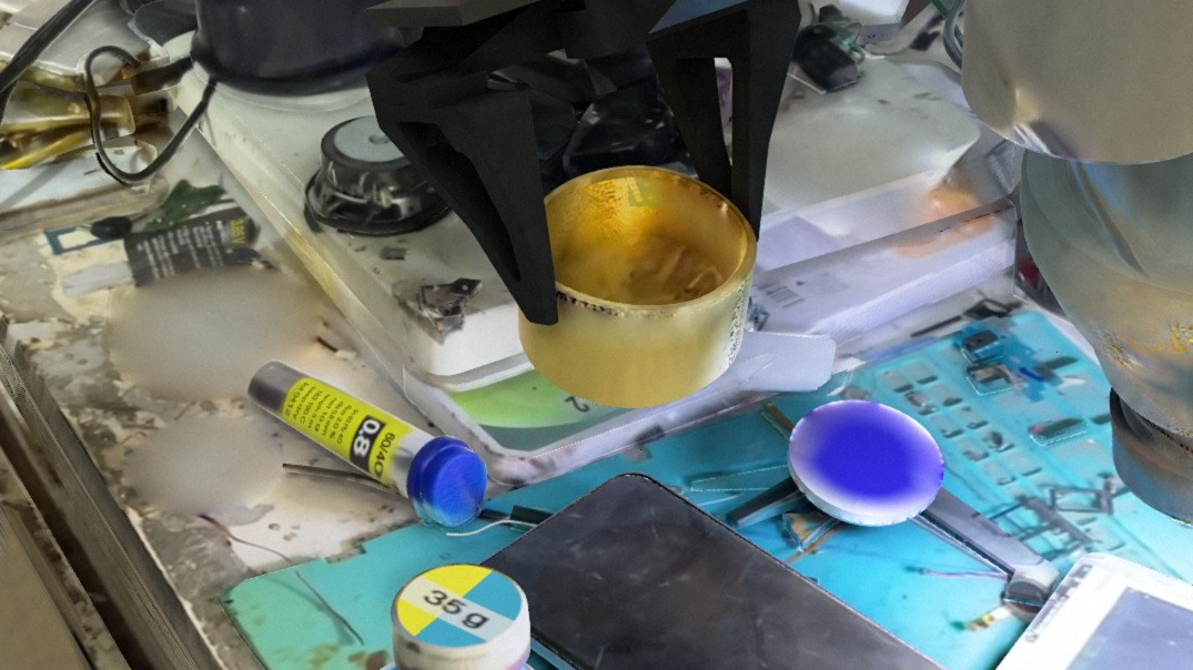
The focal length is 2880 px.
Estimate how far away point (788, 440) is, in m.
0.946
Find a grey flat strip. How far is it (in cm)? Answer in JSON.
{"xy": [967, 521], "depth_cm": 90.1}
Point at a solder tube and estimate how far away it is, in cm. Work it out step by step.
Location: (366, 425)
Endpoints: (324, 448), (352, 394)
Size in the image = √((352 - 324)² + (448 - 394)²) = 61 px
Real size ≈ 2.0 cm
Distance from the camera = focal length · real size / size in the image = 2880 · 2.0 / 61 = 94.4 cm
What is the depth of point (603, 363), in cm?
85.0
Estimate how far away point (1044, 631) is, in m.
0.842
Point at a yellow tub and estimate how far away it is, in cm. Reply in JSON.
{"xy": [687, 256], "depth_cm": 89.5}
